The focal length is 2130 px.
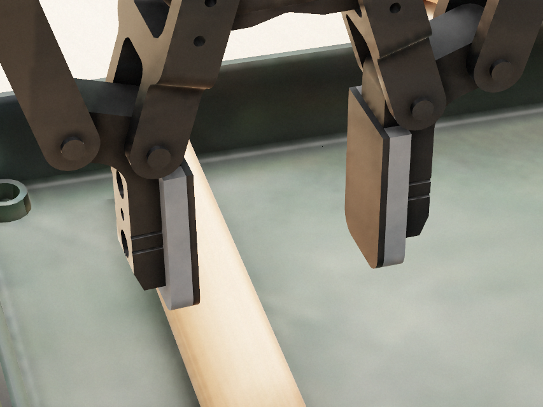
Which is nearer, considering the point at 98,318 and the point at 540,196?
the point at 98,318

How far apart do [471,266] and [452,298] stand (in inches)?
0.61

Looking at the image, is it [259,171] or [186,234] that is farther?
[259,171]

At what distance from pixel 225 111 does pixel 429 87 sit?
6.33 inches

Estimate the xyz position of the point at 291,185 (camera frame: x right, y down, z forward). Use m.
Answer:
(0.006, -0.005, 0.602)

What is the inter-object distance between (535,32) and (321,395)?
4.69 inches

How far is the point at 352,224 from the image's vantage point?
49.4 centimetres

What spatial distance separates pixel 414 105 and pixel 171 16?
0.204 ft

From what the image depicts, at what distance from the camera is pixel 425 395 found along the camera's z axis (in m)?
0.529

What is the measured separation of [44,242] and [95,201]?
23 mm

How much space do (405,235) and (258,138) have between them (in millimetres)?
143

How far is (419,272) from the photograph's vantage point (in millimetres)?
570

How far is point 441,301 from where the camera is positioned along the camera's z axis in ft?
1.836

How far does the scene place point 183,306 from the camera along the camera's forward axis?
47.1 centimetres

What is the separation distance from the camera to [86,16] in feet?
2.252

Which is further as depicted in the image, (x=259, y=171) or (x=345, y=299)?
(x=259, y=171)

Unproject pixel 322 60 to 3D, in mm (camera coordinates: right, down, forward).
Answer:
(15, -41, 612)

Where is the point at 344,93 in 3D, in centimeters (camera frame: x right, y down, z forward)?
(2.1, -3.2, 61.8)

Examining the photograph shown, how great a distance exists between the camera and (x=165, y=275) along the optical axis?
0.468 metres

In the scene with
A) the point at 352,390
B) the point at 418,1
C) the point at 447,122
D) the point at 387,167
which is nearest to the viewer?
the point at 418,1

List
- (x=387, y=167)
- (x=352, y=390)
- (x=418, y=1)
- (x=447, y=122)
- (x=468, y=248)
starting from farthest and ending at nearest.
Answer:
1. (x=447, y=122)
2. (x=468, y=248)
3. (x=352, y=390)
4. (x=387, y=167)
5. (x=418, y=1)

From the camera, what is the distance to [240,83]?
1.996 feet

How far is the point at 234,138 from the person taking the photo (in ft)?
2.011
